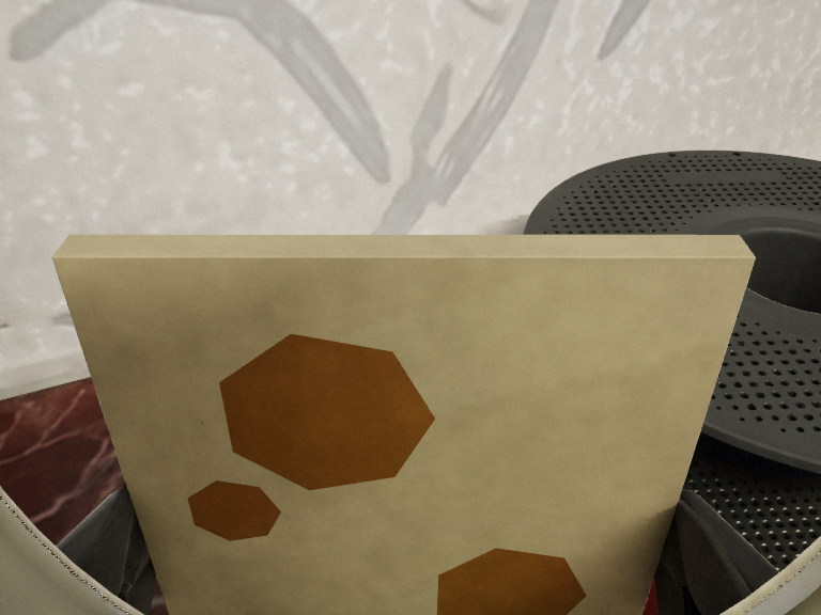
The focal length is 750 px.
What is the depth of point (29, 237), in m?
0.32
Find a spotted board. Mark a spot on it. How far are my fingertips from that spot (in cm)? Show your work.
Where the fingertips would meet: pixel (405, 527), depth ≈ 11.2 cm
Spotted board: pixel (349, 404), depth ≈ 9.3 cm
Ahead = object depth - fingertip depth = 9.3 - 11.2 = -1.9 cm
Right of the fingertips ≈ -0.7 cm
Down from the fingertips ≈ -2.1 cm
Total distance = √(ahead² + right² + down²) = √((-1.9)² + (-0.7)² + (-2.1)²) = 2.9 cm
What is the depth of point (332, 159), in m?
0.36
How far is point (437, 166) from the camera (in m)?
0.39
